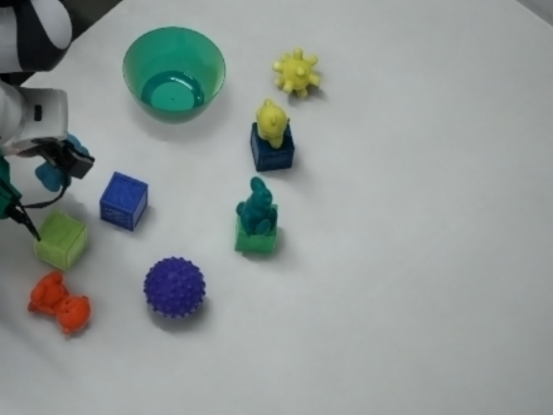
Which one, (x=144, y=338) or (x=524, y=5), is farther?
(x=524, y=5)

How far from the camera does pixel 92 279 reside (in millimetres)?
2280

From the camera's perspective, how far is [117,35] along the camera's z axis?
98.17 inches

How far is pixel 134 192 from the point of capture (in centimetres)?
229.6

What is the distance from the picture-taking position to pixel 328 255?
7.648 feet

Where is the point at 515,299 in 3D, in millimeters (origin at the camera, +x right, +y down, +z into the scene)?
(346, 133, 2320)

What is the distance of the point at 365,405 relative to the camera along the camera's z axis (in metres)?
2.218

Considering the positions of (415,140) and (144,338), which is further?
(415,140)

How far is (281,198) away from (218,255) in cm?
13.5

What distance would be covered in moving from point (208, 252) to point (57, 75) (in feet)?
1.246

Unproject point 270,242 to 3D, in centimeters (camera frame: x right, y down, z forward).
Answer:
(-0.9, 5.0, 229.5)

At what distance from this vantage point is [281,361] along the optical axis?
2.241m

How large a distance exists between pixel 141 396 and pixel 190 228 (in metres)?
0.272

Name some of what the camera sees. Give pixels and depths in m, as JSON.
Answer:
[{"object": "green bowl", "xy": [168, 66], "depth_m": 2.453}, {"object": "orange toy", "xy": [56, 294], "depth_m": 2.223}, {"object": "yellow spiky toy", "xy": [296, 73], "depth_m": 2.413}, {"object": "blue block", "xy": [116, 208], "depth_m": 2.281}, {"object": "yellow animal toy", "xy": [266, 121], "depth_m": 2.284}, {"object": "purple spiky ball", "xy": [180, 279], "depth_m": 2.199}]

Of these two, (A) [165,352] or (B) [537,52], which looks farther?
(B) [537,52]

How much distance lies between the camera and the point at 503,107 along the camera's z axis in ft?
8.156

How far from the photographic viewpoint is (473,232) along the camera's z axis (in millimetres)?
2370

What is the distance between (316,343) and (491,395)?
25.5 cm
